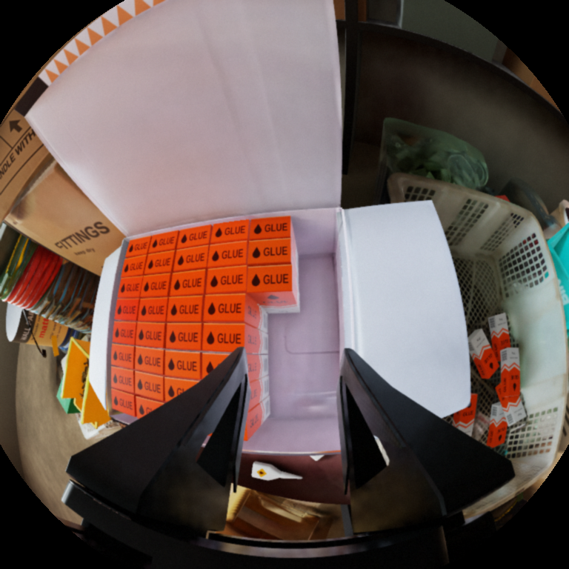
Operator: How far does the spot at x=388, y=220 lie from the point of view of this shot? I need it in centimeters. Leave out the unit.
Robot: 17.7
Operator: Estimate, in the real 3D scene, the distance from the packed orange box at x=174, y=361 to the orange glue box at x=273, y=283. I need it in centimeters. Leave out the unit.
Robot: 11.1
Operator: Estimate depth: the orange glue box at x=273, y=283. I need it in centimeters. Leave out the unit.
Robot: 18.2
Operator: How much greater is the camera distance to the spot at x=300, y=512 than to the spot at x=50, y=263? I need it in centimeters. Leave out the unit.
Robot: 14.1
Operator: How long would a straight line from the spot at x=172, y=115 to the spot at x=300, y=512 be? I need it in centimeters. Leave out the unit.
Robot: 90.3
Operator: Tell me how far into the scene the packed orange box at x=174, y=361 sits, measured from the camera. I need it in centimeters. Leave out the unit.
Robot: 17.2
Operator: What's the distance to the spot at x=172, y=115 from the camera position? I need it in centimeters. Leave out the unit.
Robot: 11.1
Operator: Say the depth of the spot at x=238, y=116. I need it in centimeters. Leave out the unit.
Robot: 11.9
